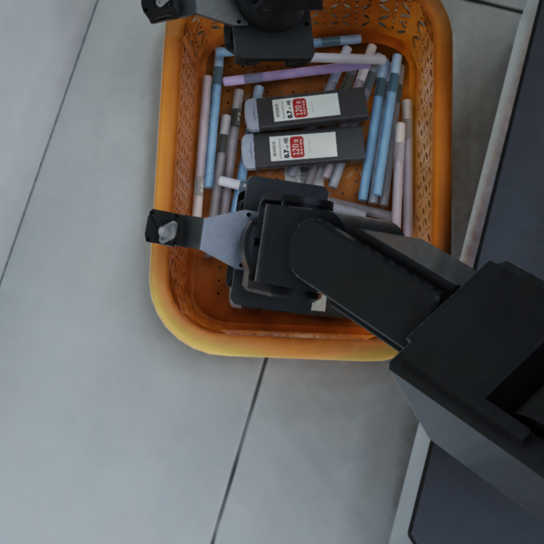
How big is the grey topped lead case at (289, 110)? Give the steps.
Actual span ~ 11.0 cm
Endpoints: (245, 116), (366, 102)
Span in the image = sqrt((366 - 245)**2 + (116 - 102)**2) = 122 px
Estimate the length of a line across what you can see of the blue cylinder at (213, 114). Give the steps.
Actual span ~ 12.6 cm
Endpoints: (207, 188), (219, 57)
Span in the image = sqrt((219 - 207)**2 + (188 - 57)**2) = 132 px
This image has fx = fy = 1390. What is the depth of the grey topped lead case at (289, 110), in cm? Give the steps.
Depth = focal length * actual span / span in the image = 1390 * 11.0 / 122 = 125.3 cm
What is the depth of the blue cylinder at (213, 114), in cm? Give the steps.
Depth = focal length * actual span / span in the image = 1390 * 12.6 / 132 = 132.7 cm
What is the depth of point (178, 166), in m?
1.204
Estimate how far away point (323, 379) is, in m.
1.224
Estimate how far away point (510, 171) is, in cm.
101.4
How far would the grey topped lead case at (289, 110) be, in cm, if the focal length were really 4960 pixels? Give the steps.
Depth = focal length * actual span / span in the image = 4960 * 11.0 / 122 = 447.2 cm
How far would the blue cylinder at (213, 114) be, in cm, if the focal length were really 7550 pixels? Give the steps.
Depth = focal length * actual span / span in the image = 7550 * 12.6 / 132 = 720.7 cm
